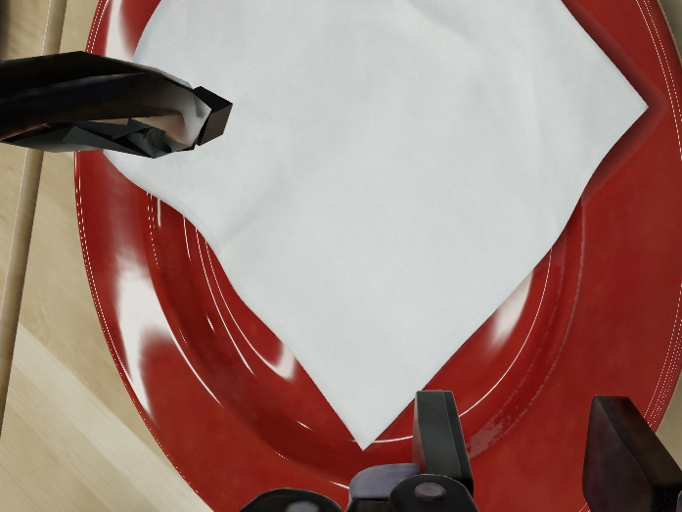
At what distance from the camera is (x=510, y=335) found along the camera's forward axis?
10.49 inches

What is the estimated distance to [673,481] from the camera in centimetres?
13.1

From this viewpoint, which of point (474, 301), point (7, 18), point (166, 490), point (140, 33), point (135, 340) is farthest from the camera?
point (7, 18)

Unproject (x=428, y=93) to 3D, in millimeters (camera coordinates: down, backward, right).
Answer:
(-51, -270, 27)

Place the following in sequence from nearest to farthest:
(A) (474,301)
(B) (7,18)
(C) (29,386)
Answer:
(A) (474,301) → (B) (7,18) → (C) (29,386)

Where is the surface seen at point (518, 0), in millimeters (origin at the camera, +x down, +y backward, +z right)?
(-69, -232, 48)

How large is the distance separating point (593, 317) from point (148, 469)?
252mm

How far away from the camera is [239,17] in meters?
0.318

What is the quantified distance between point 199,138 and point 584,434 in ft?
0.595

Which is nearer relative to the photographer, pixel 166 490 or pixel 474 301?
pixel 474 301

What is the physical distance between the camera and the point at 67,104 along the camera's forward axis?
5.4 cm

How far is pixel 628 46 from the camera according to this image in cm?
21.0

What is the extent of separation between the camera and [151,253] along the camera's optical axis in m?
0.357

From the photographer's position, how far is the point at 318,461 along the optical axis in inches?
12.46

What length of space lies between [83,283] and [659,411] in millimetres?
292

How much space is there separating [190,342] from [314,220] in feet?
0.273

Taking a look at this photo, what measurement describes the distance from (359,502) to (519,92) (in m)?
0.155

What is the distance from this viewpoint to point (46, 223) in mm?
434

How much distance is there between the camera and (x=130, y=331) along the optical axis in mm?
363

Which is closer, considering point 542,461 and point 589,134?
point 589,134

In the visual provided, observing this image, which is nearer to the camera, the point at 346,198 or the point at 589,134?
the point at 589,134

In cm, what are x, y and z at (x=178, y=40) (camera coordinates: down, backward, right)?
(-8.0, -32.9, -6.1)

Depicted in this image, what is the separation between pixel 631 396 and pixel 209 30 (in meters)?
0.202
